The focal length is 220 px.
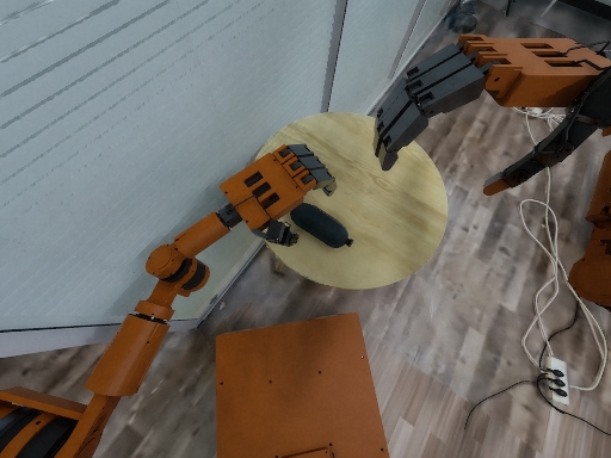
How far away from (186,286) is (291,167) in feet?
1.052

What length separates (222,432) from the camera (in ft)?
2.520

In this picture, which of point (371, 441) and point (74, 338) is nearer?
point (74, 338)

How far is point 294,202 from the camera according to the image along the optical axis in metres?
0.427

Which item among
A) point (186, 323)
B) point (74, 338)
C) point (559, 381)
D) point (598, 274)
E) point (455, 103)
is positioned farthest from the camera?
point (559, 381)

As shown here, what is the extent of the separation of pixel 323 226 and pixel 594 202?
45.1 cm

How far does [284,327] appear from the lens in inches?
35.30

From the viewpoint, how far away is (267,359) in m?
0.853

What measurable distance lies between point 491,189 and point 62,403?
0.731 m

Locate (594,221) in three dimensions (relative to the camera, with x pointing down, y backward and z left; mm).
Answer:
(-12, -345, -447)

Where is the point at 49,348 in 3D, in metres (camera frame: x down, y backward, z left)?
(0.242, -0.451, 0.517)

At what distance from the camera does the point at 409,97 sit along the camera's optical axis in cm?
31.9

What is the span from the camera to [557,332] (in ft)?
4.031

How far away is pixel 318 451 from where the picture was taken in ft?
2.471

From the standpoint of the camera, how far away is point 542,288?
1.321 meters

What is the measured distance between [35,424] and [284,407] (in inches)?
27.08

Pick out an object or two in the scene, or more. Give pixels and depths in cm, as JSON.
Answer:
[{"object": "white power strip", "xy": [551, 373], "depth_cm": 114.1}, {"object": "black glasses case", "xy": [315, 220], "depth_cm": 56.6}]

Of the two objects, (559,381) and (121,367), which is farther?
(559,381)
